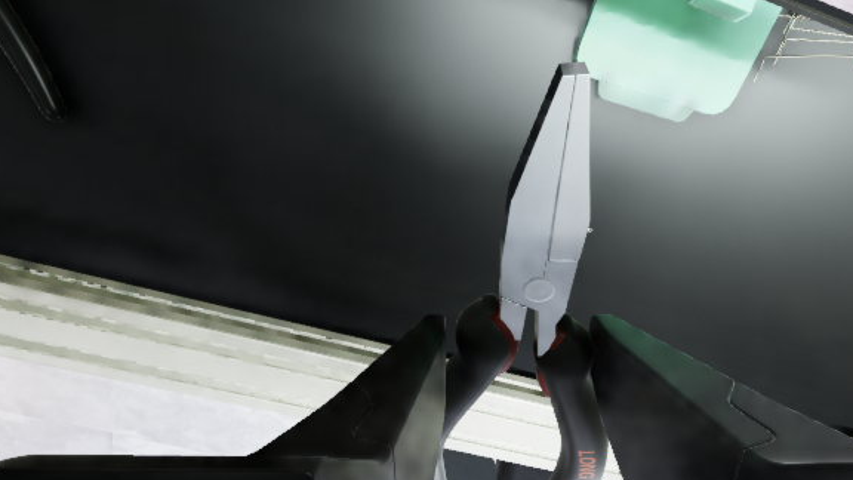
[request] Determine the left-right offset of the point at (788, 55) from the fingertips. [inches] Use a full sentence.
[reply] Measured sideways from the fingers, the position of the point at (788, 55) is 4 inches to the right.
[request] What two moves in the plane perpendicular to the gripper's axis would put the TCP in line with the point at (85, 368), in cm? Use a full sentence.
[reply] The alignment correction needed for the point at (85, 368) in the gripper's frame is 17 centimetres to the left and 7 centimetres down.
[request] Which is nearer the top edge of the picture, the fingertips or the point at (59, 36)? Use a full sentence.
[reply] The point at (59, 36) is nearer the top of the picture than the fingertips.
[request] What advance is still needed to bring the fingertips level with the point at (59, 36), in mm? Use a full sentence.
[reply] The point at (59, 36) lies ahead of the gripper tips, along the gripper axis, by 110 millimetres.
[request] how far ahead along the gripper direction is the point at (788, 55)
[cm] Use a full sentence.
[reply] Ignoring sideways offset, the point at (788, 55) is ahead of the fingertips along the approach axis by 12 centimetres.
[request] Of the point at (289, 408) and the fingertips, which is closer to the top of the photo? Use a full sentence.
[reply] The fingertips are closer to the top edge than the point at (289, 408).
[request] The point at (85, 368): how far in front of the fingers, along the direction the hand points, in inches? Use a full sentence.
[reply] Depth-wise, along the approach, the point at (85, 368) lies in front of the fingers by 3 inches.
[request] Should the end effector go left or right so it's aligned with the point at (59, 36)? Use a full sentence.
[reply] Relative to the gripper, the point at (59, 36) is on the left.
